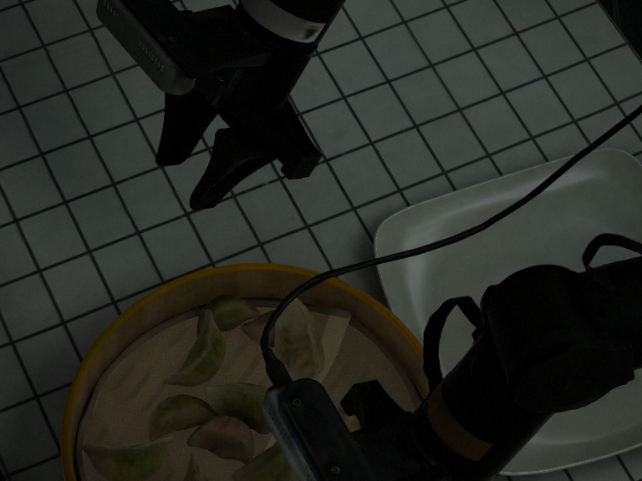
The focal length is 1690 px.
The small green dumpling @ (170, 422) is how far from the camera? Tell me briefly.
Estimated at 1151 millimeters.
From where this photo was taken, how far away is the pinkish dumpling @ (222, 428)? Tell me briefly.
Roughly 1144 millimeters.
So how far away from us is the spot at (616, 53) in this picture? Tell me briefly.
The spot at (616, 53) sits about 1378 millimeters away.
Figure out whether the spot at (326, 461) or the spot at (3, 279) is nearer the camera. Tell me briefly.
The spot at (326, 461), I think.
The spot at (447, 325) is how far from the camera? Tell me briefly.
That's 1239 millimeters.
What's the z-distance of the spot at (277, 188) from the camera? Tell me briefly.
The depth is 1296 millimeters.
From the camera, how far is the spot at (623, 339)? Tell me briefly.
858 millimeters or so.
